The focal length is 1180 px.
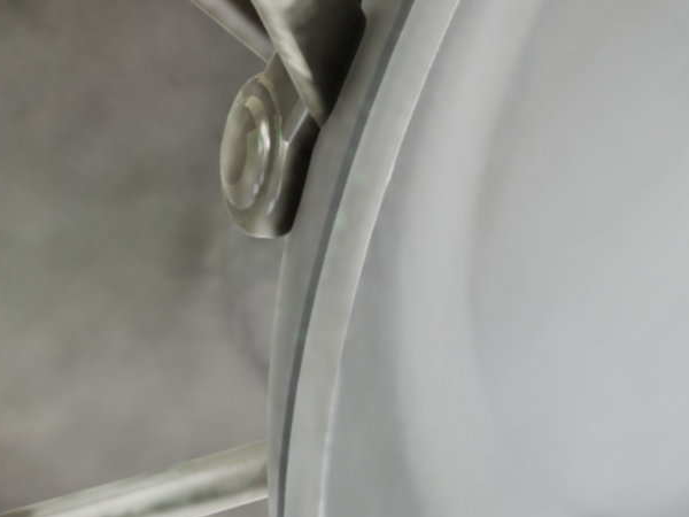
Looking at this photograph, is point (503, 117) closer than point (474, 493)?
Yes

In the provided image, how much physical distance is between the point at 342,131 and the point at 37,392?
12.6 centimetres

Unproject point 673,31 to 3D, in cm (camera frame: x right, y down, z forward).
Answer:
(3.8, -2.6, 13.7)

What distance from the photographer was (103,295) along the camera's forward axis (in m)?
0.189

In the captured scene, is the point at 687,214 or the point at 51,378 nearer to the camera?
the point at 687,214

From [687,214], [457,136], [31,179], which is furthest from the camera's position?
[31,179]

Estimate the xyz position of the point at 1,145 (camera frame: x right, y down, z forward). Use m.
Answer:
(-0.050, -0.016, 0.172)

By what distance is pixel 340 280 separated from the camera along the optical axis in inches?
3.17

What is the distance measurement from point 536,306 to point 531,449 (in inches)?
0.88

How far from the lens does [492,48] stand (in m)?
0.127

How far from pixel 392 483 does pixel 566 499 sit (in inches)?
1.40

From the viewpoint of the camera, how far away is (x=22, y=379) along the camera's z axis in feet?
0.624

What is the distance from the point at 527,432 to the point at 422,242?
0.037 metres

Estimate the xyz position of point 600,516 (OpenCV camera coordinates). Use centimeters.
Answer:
(3.7, 3.7, 17.0)

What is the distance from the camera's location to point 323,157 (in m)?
0.084

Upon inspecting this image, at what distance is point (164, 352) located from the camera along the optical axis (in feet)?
0.651

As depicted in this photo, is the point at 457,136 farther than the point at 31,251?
No

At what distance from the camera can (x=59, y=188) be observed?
17.9 centimetres

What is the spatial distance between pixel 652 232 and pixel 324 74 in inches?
3.15

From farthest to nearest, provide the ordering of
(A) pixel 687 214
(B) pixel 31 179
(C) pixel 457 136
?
1. (B) pixel 31 179
2. (A) pixel 687 214
3. (C) pixel 457 136

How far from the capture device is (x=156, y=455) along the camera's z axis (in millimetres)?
207

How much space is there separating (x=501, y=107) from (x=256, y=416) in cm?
9.8

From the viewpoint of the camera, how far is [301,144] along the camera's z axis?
0.089 metres
